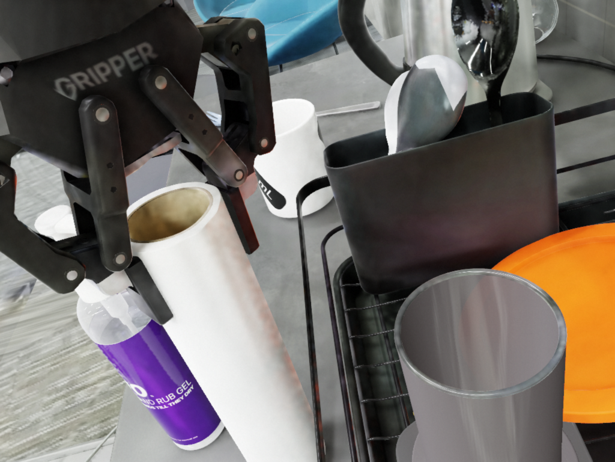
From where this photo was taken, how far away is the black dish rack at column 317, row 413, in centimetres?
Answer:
about 25.4 centimeters
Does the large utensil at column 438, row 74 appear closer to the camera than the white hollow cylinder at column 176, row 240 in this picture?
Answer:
no
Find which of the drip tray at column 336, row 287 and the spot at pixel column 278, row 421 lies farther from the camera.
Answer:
the drip tray at column 336, row 287
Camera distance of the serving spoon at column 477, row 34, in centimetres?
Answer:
about 37.8 centimeters
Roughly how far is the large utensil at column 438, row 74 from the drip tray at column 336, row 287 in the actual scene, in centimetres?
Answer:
about 17.9 centimeters
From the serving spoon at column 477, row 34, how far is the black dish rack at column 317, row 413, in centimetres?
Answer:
about 28.4 centimeters
